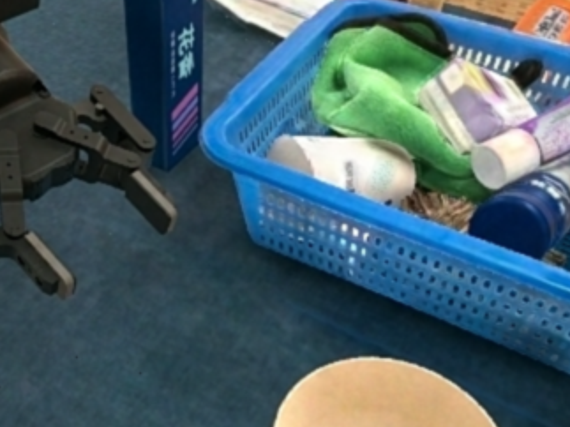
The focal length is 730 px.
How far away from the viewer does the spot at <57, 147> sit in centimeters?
About 42.6 centimeters
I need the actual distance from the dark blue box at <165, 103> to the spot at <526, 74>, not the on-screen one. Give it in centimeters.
About 28.3 centimeters
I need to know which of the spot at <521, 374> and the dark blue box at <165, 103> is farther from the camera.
The dark blue box at <165, 103>
